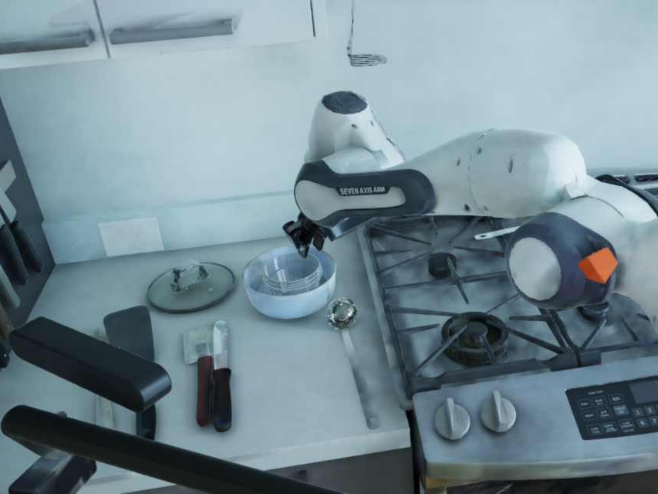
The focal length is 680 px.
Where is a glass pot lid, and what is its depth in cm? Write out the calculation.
Location: (192, 288)
Endpoints: (155, 308), (227, 267)
Span in the image = √((227 − 155)² + (308 − 267)²) = 83 px
Actual span ≈ 17.3 cm
Distance = focal length × actual span ÷ span in the image = 680 × 17.3 ÷ 83 = 141.7 cm
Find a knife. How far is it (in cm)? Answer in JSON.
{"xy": [21, 238], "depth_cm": 128.4}
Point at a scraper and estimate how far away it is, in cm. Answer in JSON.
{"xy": [197, 340], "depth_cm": 122.2}
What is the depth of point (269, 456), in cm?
100.7
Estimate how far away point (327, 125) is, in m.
1.02
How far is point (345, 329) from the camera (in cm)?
123.0
